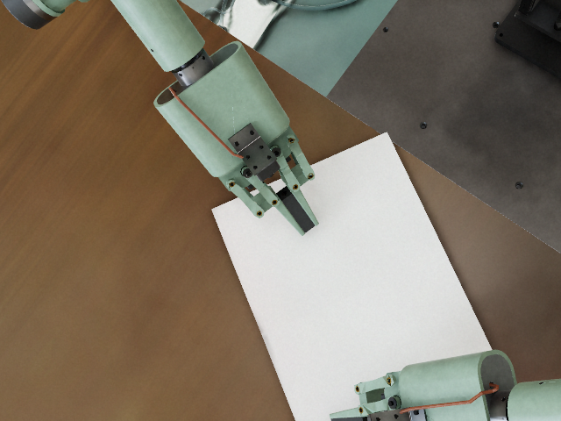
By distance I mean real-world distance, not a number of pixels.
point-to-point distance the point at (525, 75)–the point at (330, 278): 627 mm.
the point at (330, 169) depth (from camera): 761 mm.
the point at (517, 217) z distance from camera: 1103 mm.
